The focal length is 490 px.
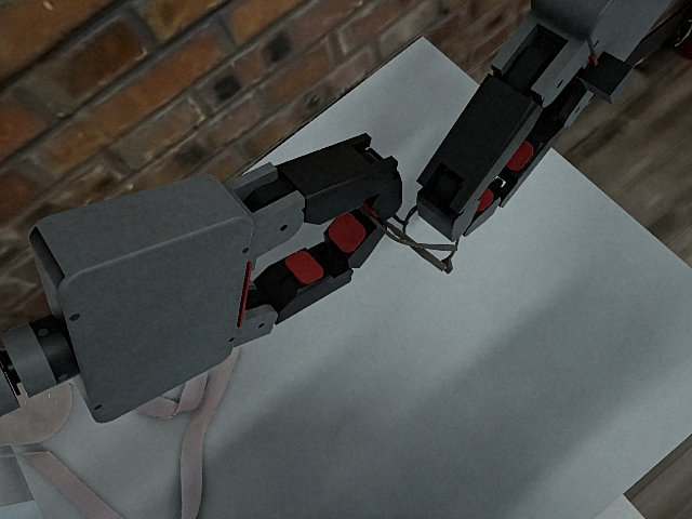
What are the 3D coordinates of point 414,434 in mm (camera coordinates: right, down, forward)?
(79, 201, 560)

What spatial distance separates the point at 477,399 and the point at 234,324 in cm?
31.9

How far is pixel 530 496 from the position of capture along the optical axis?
20.57 inches

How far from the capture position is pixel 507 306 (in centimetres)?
58.7

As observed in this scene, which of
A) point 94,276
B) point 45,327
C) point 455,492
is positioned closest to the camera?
point 94,276

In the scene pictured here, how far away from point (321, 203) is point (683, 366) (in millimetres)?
464

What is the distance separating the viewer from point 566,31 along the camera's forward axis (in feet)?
1.002

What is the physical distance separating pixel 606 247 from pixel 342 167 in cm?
39.8

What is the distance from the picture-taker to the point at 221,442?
59.1 centimetres

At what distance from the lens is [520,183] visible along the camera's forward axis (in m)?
0.457

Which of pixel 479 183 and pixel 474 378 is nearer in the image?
pixel 479 183

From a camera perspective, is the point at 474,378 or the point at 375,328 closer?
the point at 474,378

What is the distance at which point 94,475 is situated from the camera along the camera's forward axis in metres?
0.604

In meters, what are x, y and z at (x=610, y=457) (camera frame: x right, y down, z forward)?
(0.284, 0.213, 0.522)

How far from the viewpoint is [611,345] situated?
1.822 feet

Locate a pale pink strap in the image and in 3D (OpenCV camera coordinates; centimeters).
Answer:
(197, 400), at (-18.4, 17.5, 60.3)

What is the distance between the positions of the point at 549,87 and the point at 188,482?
21.78 inches

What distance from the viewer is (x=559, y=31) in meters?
0.307
